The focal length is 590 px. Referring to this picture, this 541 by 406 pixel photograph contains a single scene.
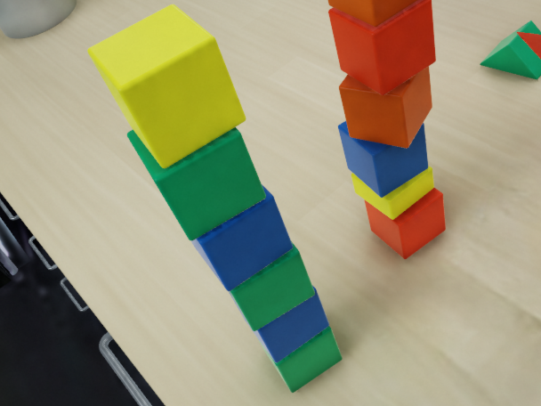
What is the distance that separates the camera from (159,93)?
6.32 inches

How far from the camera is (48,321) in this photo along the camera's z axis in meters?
1.544

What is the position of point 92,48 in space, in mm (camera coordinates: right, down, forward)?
(-50, -44, 173)

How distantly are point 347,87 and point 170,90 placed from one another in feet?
0.357

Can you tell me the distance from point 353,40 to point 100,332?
4.503 ft

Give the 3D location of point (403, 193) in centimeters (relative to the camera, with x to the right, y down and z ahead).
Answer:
(6.4, -0.4, 28.4)

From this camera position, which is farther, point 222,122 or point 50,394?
point 50,394

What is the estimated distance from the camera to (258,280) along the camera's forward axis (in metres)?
0.216

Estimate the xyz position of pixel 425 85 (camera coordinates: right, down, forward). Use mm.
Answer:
(68, -51, 258)

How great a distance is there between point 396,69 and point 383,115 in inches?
0.87

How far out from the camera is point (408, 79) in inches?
9.58

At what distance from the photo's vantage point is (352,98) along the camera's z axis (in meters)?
0.253

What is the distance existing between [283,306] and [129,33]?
0.382 ft

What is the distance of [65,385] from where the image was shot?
1.395 m

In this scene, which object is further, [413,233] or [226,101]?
[413,233]

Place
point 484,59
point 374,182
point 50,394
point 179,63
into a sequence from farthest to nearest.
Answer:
point 50,394, point 484,59, point 374,182, point 179,63

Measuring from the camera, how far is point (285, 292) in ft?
0.747

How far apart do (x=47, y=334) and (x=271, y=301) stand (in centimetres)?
143.8

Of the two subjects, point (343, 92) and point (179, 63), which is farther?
point (343, 92)

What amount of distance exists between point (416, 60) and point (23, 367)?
146.8 centimetres

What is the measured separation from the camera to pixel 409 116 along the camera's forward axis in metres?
0.250

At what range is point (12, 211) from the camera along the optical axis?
190.1cm

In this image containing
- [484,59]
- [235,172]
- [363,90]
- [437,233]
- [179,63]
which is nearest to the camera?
[179,63]
